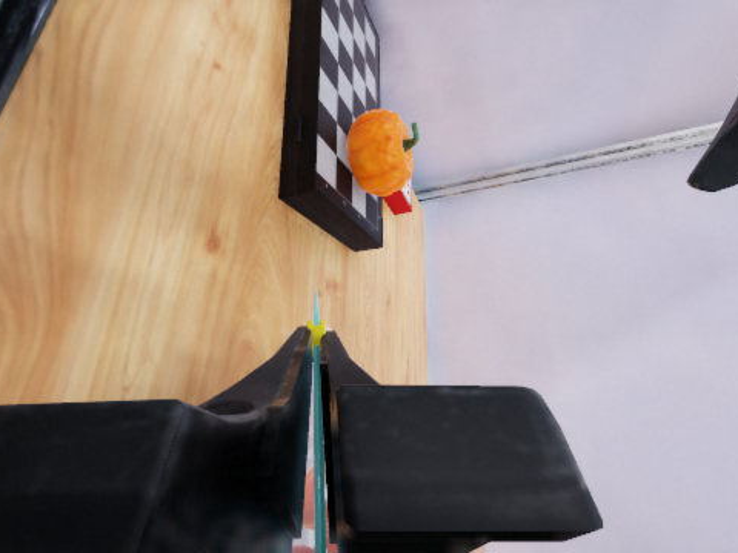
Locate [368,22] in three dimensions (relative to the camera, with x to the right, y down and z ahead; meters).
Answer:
(-0.006, -0.333, 0.460)

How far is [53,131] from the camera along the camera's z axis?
139 millimetres

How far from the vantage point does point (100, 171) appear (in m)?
0.16

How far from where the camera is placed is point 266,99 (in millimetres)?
294

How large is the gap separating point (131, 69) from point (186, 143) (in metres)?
0.04

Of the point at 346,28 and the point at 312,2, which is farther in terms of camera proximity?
the point at 346,28

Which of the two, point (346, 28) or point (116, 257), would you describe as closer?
point (116, 257)

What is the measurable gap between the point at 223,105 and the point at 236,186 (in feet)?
0.19

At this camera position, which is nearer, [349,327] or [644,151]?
[349,327]

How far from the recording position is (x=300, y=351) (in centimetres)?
10.8

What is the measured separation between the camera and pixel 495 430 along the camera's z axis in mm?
34

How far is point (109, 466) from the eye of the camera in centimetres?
2.7

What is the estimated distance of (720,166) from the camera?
0.22 metres

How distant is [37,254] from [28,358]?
0.04m

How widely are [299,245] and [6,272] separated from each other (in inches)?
8.45

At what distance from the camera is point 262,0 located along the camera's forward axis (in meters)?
0.30

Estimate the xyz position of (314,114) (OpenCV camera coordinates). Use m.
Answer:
(-0.050, -0.140, 0.299)
